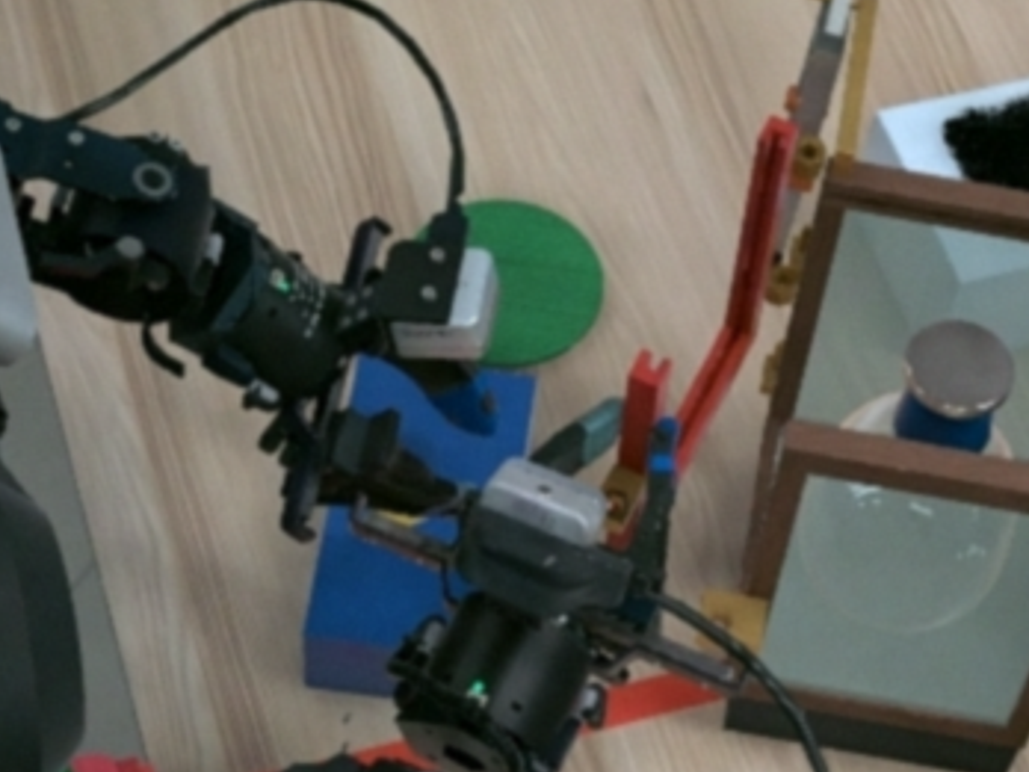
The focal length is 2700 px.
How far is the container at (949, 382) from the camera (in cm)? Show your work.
Real size ≈ 4.5 cm
Endpoints: (902, 374), (1008, 393)
Size in the image = sqrt((1008 - 902)^2 + (393 - 374)^2) = 108 px
Depth = focal length * real size / size in the image = 2700 * 4.5 / 108 = 112.5 cm
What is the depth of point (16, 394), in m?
2.168
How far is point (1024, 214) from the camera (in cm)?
112.1
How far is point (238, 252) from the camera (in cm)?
112.7
